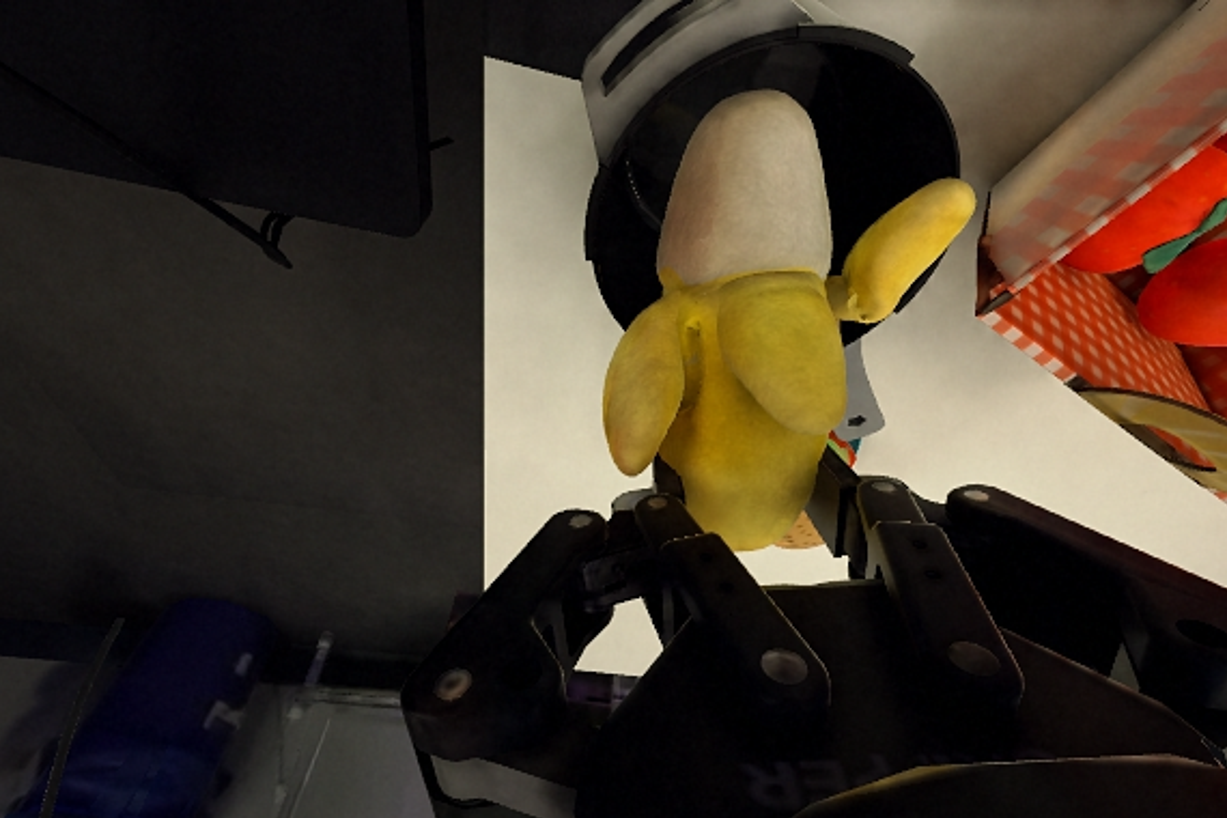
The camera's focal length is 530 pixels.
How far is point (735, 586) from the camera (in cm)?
8.9
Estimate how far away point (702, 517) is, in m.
0.146
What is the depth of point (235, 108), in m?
0.274
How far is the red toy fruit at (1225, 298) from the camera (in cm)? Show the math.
Real size ≈ 4.4 cm
Endpoints: (1225, 236), (1225, 346)
Size in the image = 346 - 236 = 110 px
Depth = focal length · real size / size in the image = 530 · 4.4 / 110 = 21.2 cm
